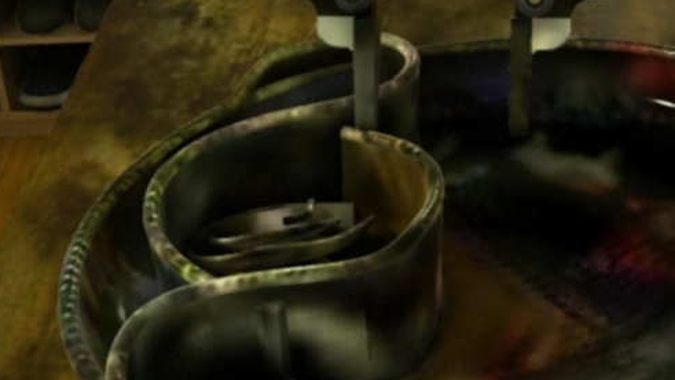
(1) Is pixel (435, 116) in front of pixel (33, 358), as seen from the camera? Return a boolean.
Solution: False
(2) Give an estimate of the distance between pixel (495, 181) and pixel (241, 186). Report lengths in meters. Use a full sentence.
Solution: The actual distance between pixel (495, 181) and pixel (241, 186) is close to 0.100 m.
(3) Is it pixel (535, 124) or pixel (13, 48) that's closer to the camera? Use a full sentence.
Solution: Depth-wise, of pixel (535, 124) and pixel (13, 48), the nearer is pixel (535, 124).
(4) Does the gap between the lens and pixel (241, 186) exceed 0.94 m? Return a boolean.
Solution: False
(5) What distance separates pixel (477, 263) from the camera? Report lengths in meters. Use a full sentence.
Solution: Along the camera's viewing axis, pixel (477, 263) is 0.461 m out.
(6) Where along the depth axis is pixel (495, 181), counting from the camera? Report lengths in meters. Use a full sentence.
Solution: The range from the camera to pixel (495, 181) is 0.498 m.
